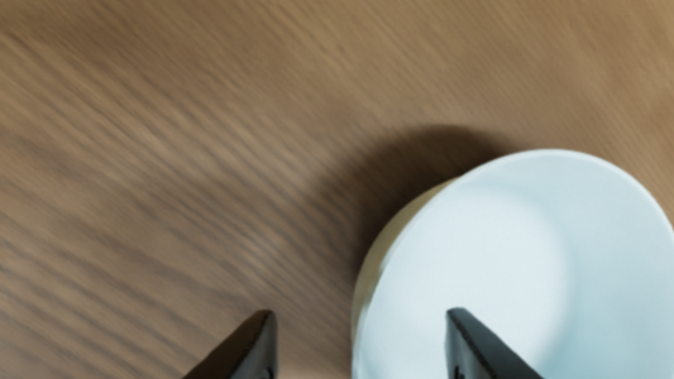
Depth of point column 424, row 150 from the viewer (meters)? Roughly 0.154m.
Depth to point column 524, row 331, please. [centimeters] Roughly 16.3cm.
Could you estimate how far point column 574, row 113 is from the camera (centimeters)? Roughly 16.6cm.
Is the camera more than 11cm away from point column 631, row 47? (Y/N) Y.
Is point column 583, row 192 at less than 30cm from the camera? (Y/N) Y.
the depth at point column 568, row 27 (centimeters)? Roughly 16.3cm.
